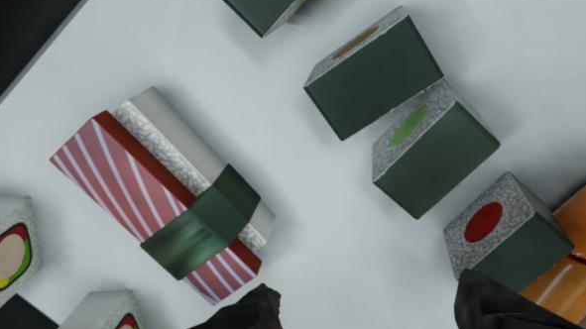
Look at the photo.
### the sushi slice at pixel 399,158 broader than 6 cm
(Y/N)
N

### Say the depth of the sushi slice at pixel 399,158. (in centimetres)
15.0 cm

